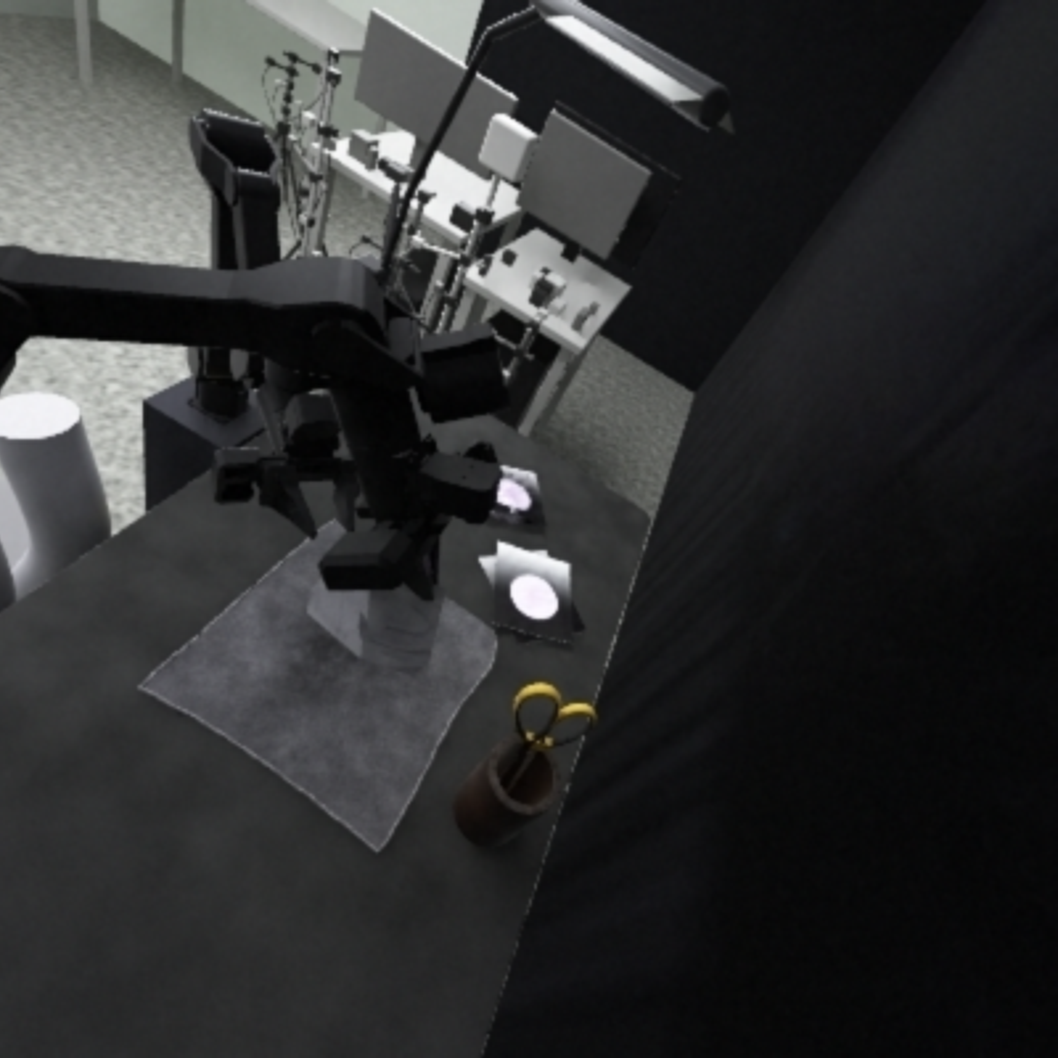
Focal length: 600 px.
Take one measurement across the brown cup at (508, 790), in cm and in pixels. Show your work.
Physical size ≈ 13.4 cm
Edge pixels: (464, 835), (549, 750)
Size in pixels = sqrt((549 - 464)^2 + (835 - 750)^2) = 120 px
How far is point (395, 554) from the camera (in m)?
0.426
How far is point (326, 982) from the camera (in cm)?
53.4
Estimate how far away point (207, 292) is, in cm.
36.5
